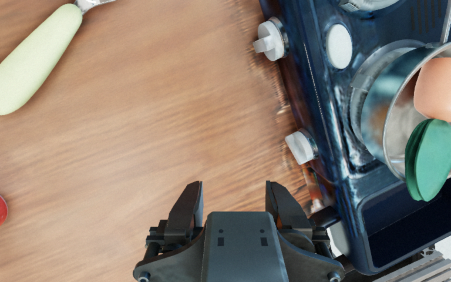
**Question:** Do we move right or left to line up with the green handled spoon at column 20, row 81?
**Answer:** left

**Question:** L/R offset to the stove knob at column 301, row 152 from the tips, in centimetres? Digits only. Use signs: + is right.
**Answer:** +5.9

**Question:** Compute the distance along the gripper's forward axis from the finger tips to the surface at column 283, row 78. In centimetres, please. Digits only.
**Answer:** 6.6

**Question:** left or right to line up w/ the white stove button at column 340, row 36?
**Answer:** right

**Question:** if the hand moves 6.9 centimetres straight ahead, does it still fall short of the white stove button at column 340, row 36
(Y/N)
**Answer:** N

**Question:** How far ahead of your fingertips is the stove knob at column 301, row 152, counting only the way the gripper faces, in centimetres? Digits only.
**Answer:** 4.4

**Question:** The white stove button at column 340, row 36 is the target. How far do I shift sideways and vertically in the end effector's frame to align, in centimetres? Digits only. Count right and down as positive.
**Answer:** [+7.1, -10.3]

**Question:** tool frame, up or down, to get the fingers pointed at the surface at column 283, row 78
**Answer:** up

